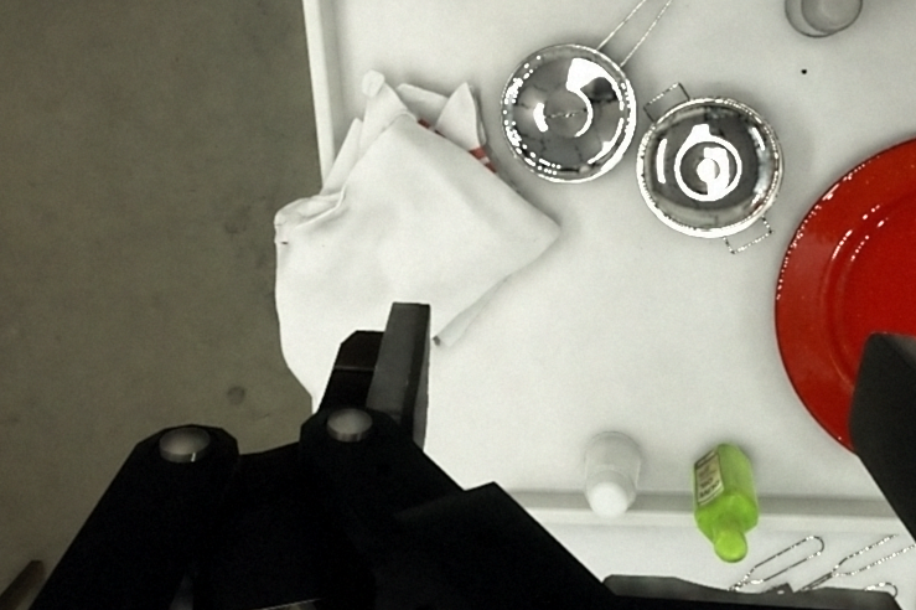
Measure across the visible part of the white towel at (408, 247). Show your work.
Physical span: about 21.6 cm
Endpoints: (293, 373), (484, 166)
Span in pixels = sqrt((484 - 293)^2 + (373 - 166)^2) = 282 px
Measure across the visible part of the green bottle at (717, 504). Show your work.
Physical span: about 4.4 cm
Endpoints: (694, 509), (755, 497)
Span in pixels = sqrt((755 - 694)^2 + (509 - 497)^2) = 62 px
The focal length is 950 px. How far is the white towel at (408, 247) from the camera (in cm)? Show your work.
Distance = focal length * physical span / span in pixels = 950 * 21.6 / 282 = 72.8 cm
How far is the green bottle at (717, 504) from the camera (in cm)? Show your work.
Distance = focal length * physical span / span in pixels = 950 * 4.4 / 62 = 67.4 cm
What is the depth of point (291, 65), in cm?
152.9
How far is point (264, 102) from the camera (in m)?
1.549
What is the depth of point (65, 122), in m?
1.629
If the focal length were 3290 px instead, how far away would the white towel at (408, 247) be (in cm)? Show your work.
Distance = focal length * physical span / span in pixels = 3290 * 21.6 / 282 = 252.0 cm
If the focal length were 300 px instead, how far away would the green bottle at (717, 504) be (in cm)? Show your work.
Distance = focal length * physical span / span in pixels = 300 * 4.4 / 62 = 21.3 cm
